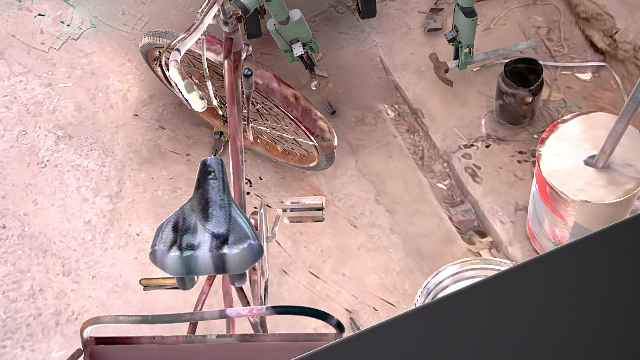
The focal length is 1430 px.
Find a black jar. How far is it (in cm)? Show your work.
Pixel: (508, 109)
Endpoints: (514, 125), (523, 57)
Apparent size = √((523 − 514)² + (125 − 57)²) = 69 px
Physical size ≈ 19.7 cm
Distance from the camera = focal length × physical size ÷ apparent size = 1430 × 19.7 ÷ 69 = 408.3 cm
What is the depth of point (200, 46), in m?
3.456
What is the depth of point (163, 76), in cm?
388.0
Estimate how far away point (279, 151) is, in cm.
394.2
